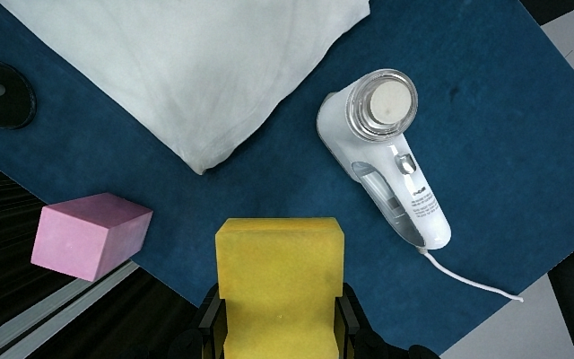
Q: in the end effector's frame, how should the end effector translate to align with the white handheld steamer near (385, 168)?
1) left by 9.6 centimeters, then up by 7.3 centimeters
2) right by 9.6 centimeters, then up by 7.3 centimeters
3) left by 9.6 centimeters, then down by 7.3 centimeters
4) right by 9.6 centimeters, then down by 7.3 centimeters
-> 2
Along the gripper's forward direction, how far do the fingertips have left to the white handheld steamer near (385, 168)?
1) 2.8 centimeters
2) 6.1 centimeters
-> 2
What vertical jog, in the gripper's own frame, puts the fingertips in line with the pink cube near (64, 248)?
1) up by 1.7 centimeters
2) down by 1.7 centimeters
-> 2
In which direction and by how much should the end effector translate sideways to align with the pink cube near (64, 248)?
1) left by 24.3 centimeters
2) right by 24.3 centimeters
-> 1
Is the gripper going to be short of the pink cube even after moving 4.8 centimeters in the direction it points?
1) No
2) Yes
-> 2
